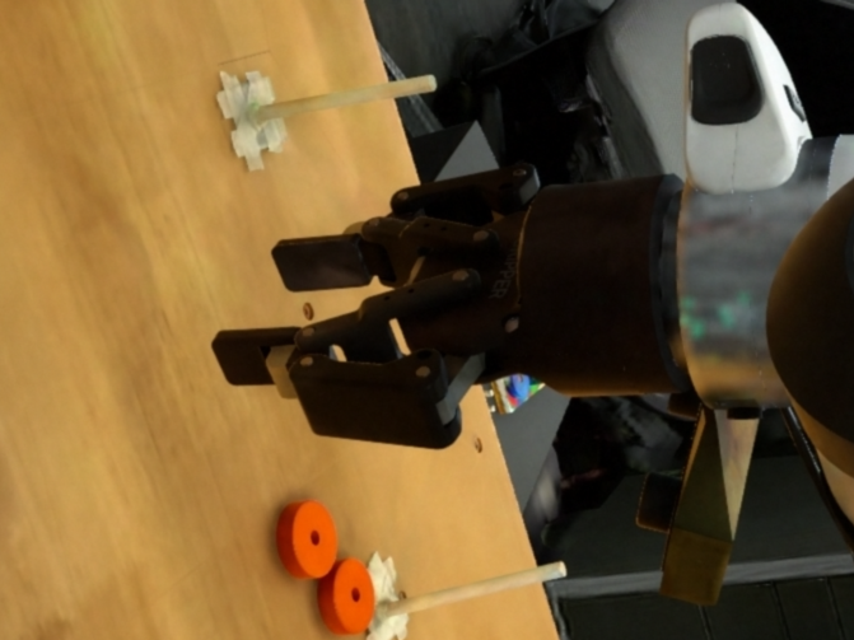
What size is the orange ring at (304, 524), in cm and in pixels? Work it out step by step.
True span ≈ 3.7 cm
Edges: (306, 500), (306, 578)
Apparent span = 578 - 500 = 78 px
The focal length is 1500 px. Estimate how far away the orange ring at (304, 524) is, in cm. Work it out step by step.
Distance from the camera = focal length × true span / apparent span = 1500 × 3.7 / 78 = 71.2 cm
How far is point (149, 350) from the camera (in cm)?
64.0
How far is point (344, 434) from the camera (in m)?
0.515
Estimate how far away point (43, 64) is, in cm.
61.1
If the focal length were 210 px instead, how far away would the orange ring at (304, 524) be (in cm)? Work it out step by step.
Distance from the camera = focal length × true span / apparent span = 210 × 3.7 / 78 = 10.0 cm
